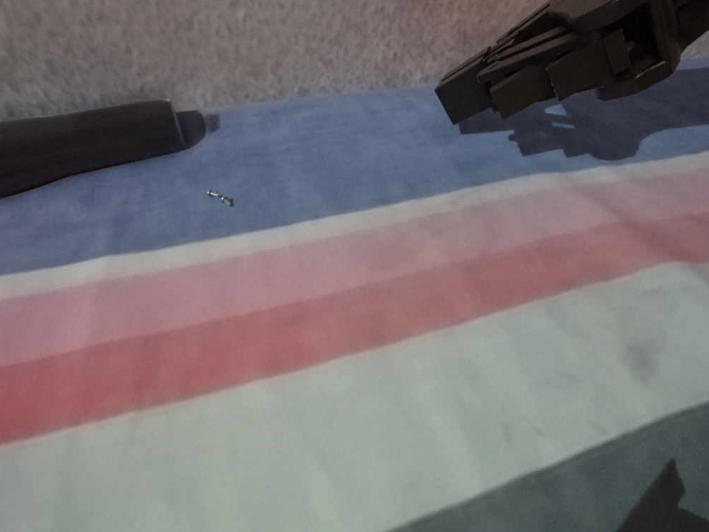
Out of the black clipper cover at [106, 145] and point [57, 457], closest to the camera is point [57, 457].
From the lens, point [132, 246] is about 12.1 centimeters away.
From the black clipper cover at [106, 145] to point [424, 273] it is 13.7 centimeters.
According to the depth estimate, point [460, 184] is 14.5 centimeters from the camera.
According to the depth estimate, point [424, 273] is 11.5 centimeters from the camera.
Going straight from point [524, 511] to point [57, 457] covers 10.6 centimeters.
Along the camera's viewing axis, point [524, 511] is 7.6 centimeters out.
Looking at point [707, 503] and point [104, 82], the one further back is point [104, 82].
